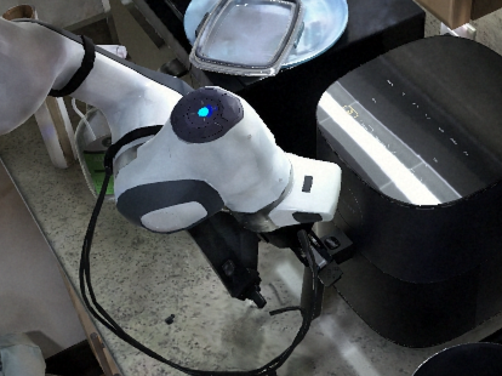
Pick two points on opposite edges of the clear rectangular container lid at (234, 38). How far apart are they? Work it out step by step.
True size ~ 13.6 cm
Edges: (196, 38), (300, 38)
Size in the image = 300 - 196 = 104 px
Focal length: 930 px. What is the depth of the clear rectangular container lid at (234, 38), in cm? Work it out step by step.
Depth = focal length * true size / size in the image = 930 * 13.6 / 104 = 121.6 cm
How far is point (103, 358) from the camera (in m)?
1.537
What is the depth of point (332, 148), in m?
1.097
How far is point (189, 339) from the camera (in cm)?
127.6
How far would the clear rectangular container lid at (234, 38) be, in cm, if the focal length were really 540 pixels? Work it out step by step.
Depth = focal length * true size / size in the image = 540 * 13.6 / 104 = 70.6 cm
